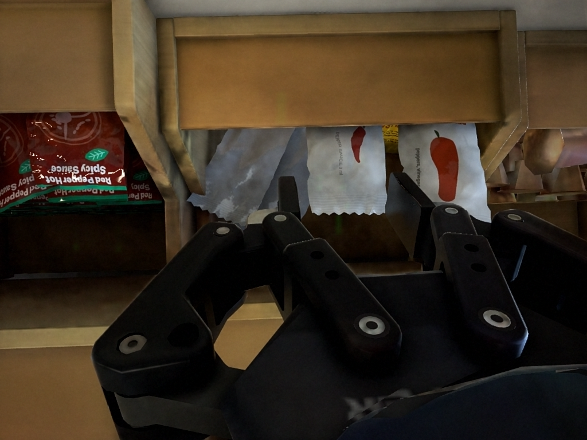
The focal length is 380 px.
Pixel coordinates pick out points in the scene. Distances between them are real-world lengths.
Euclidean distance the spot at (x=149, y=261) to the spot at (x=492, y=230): 251 millimeters
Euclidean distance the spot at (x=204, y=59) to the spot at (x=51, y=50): 60 millimeters
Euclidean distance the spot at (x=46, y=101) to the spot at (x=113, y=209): 106 millimeters
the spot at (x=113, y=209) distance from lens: 244 millimeters
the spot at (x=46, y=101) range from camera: 148 millimeters
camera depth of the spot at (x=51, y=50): 148 millimeters
